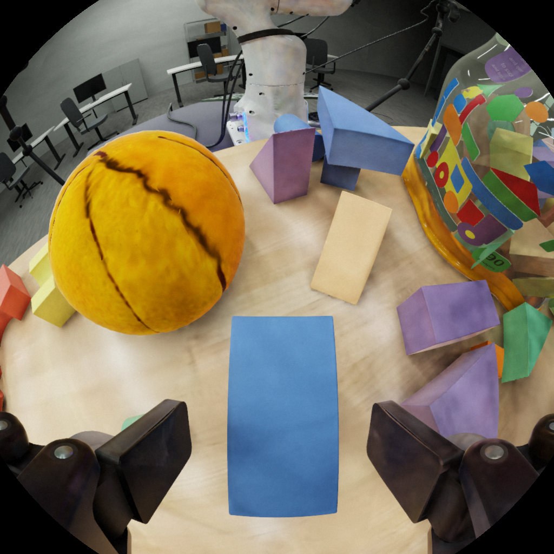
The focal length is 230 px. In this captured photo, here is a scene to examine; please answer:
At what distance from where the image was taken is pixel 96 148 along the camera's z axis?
0.561 m

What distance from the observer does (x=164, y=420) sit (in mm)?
45

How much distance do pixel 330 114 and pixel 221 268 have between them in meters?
0.167

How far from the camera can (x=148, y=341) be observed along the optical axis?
14.6cm

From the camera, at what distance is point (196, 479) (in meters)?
0.100

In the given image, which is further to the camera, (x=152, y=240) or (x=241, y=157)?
(x=241, y=157)

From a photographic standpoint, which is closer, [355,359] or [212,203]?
[212,203]

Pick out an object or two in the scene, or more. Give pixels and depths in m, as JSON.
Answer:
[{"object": "blue rectangular block", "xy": [265, 351], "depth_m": 0.073}, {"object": "purple block", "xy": [270, 164], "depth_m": 0.172}, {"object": "green block", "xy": [522, 331], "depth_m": 0.114}, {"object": "orange basketball", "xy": [156, 271], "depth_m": 0.086}, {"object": "blue wedge block", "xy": [345, 125], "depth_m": 0.152}]

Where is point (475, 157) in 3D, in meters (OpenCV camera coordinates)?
(0.136, -0.082, 0.098)

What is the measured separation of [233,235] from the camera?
119mm

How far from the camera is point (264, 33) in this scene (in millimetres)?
198

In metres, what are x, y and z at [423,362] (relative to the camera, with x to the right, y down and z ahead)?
(0.110, 0.064, 0.137)

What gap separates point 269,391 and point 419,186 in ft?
0.820

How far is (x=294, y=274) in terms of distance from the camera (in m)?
0.172

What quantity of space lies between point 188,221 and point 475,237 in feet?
0.697

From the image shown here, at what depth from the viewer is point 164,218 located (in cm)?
8.3

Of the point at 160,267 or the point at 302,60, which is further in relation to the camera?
the point at 302,60

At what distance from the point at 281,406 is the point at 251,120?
44.7 cm
